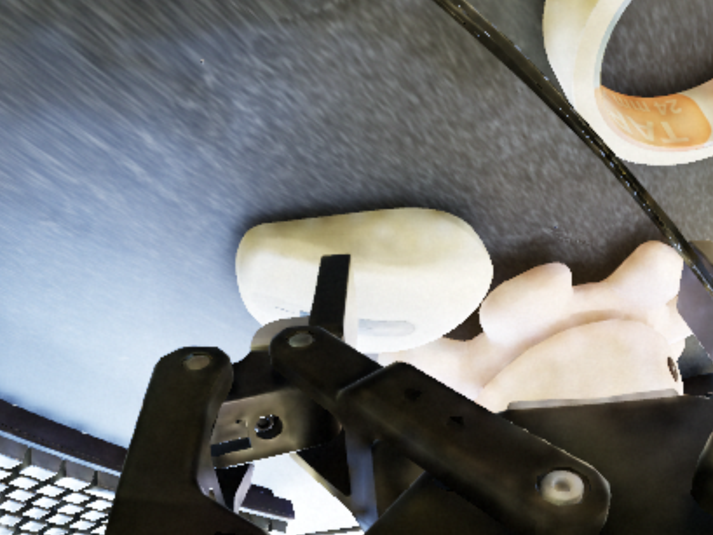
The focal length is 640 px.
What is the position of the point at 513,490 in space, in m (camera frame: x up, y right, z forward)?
(-0.027, 0.019, 0.073)

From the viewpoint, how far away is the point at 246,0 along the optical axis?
5.97 inches

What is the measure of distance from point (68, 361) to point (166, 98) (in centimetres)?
16.8

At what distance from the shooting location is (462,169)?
8.44 inches

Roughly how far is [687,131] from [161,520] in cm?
18.5

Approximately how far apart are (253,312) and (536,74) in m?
0.177

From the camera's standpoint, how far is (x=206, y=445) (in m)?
0.095

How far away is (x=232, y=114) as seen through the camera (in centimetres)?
18.2

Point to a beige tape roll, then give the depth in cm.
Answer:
[581,39], 14.3 cm

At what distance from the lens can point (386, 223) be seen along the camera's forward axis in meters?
0.217

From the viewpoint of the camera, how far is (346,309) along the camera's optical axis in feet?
0.433

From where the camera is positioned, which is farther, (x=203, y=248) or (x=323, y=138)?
(x=203, y=248)

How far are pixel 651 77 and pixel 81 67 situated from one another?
17.4cm

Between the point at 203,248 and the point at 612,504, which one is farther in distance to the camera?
the point at 203,248

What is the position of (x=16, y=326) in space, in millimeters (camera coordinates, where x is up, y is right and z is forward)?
(-26, -151, 256)

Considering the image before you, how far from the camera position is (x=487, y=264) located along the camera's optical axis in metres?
0.225

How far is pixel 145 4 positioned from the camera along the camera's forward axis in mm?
148
